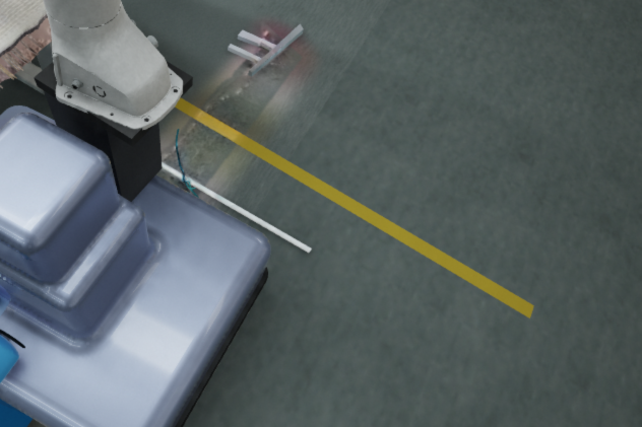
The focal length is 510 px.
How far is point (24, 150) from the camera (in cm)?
79.0
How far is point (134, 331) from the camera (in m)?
1.048
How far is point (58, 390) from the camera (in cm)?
97.7
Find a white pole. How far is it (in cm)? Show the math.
Position in the image: (303, 246)
Edges: (184, 178), (309, 250)
Apparent size = √((309 - 184)² + (250 - 178)²) = 144 px
True size ≈ 45.7 cm
Distance = focal length · true size / apparent size = 510 · 45.7 / 144 = 161.9 cm
